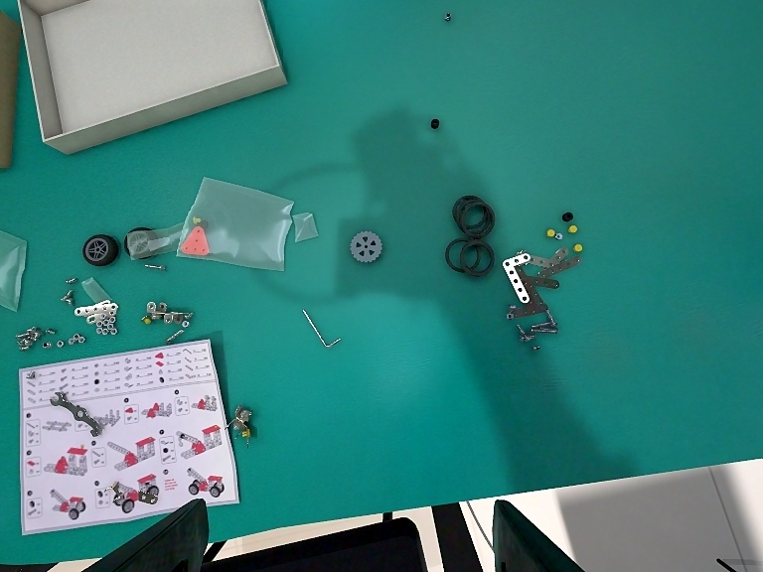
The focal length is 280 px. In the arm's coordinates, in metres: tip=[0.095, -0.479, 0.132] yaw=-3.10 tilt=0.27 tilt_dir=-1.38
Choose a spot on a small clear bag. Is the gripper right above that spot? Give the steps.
Small clear bag: pixel (302, 228)
Spot straight below the gripper: (380, 371)
Gap right in the image ~ -0.086 m
Gap up in the image ~ 0.153 m
Image right, in the arm's axes = (cos(yaw), sin(yaw)) = (cos(-3.10), sin(-3.10)) = (-0.999, -0.042)
Image up, in the arm's axes = (-sin(yaw), cos(yaw)) = (0.042, -0.999)
Move = gap right * image right + gap up * image up = -0.086 * (-0.999, -0.042) + 0.153 * (0.042, -0.999) = (0.092, -0.149) m
Target = tip + move = (0.095, -0.479) + (0.092, -0.149) = (0.187, -0.628) m
Distance to move = sqrt(0.092**2 + (-0.149)**2) = 0.175 m
Lined up (within 0.02 m)? 0.175 >= 0.02, so no
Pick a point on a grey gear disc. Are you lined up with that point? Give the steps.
Grey gear disc: pixel (354, 242)
Spot straight below the gripper: (380, 371)
Gap right in the image ~ -0.028 m
Gap up in the image ~ 0.136 m
Image right, in the arm's axes = (cos(yaw), sin(yaw)) = (cos(-3.10), sin(-3.10)) = (-0.999, -0.042)
Image up, in the arm's axes = (-sin(yaw), cos(yaw)) = (0.042, -0.999)
Move = gap right * image right + gap up * image up = -0.028 * (-0.999, -0.042) + 0.136 * (0.042, -0.999) = (0.034, -0.135) m
Target = tip + move = (0.095, -0.479) + (0.034, -0.135) = (0.129, -0.614) m
Distance to move = sqrt(0.034**2 + (-0.135)**2) = 0.139 m
Lined up (within 0.02 m)? 0.139 >= 0.02, so no
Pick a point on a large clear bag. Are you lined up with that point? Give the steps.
Large clear bag: pixel (229, 226)
Spot straight below the gripper: (380, 371)
Gap right in the image ~ -0.167 m
Gap up in the image ~ 0.156 m
Image right, in the arm's axes = (cos(yaw), sin(yaw)) = (cos(-3.10), sin(-3.10)) = (-0.999, -0.042)
Image up, in the arm's axes = (-sin(yaw), cos(yaw)) = (0.042, -0.999)
Move = gap right * image right + gap up * image up = -0.167 * (-0.999, -0.042) + 0.156 * (0.042, -0.999) = (0.173, -0.149) m
Target = tip + move = (0.095, -0.479) + (0.173, -0.149) = (0.268, -0.628) m
Distance to move = sqrt(0.173**2 + (-0.149)**2) = 0.228 m
Lined up (within 0.02 m)? 0.228 >= 0.02, so no
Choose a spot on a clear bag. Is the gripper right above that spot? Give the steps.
Clear bag: pixel (138, 245)
Spot straight below the gripper: (380, 371)
Gap right in the image ~ -0.264 m
Gap up in the image ~ 0.134 m
Image right, in the arm's axes = (cos(yaw), sin(yaw)) = (cos(-3.10), sin(-3.10)) = (-0.999, -0.042)
Image up, in the arm's axes = (-sin(yaw), cos(yaw)) = (0.042, -0.999)
Move = gap right * image right + gap up * image up = -0.264 * (-0.999, -0.042) + 0.134 * (0.042, -0.999) = (0.269, -0.123) m
Target = tip + move = (0.095, -0.479) + (0.269, -0.123) = (0.364, -0.602) m
Distance to move = sqrt(0.269**2 + (-0.123)**2) = 0.296 m
Lined up (within 0.02 m)? 0.296 >= 0.02, so no
